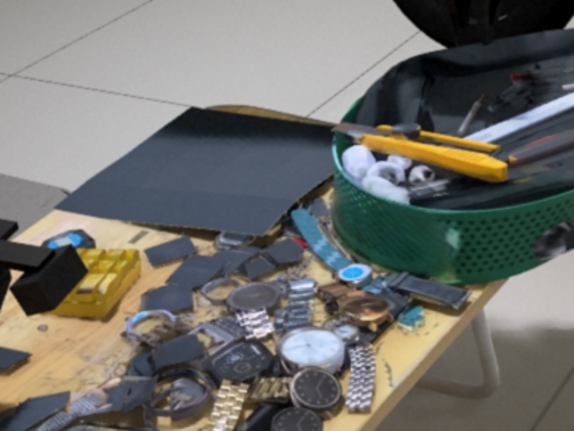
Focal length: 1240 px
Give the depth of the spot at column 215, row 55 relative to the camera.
The estimated depth of the spot at column 215, row 55 from the camera is 2.20 metres.
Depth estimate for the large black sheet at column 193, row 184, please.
The camera sees the large black sheet at column 193, row 184 at a depth of 1.15 metres.
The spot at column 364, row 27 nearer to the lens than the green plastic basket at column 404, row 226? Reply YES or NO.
NO.
